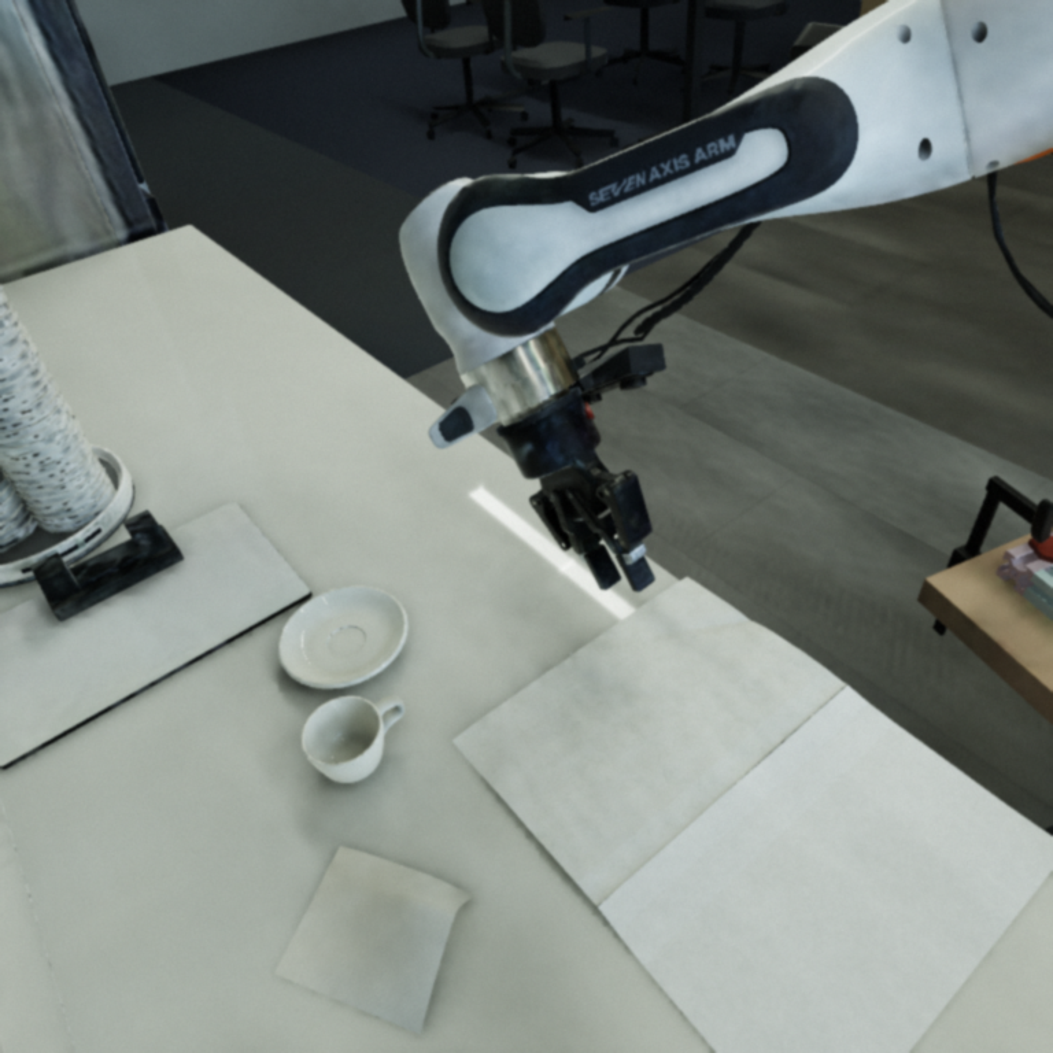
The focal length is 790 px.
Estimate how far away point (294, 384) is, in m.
1.120
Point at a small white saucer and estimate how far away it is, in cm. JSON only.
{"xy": [335, 631], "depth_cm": 76.3}
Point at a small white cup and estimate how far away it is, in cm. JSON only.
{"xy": [340, 736], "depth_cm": 67.0}
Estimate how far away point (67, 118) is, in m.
1.441
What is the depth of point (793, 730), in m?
0.644
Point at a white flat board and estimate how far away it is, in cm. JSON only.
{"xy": [215, 576], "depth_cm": 83.4}
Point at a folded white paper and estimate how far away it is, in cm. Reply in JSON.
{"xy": [939, 854], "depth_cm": 56.7}
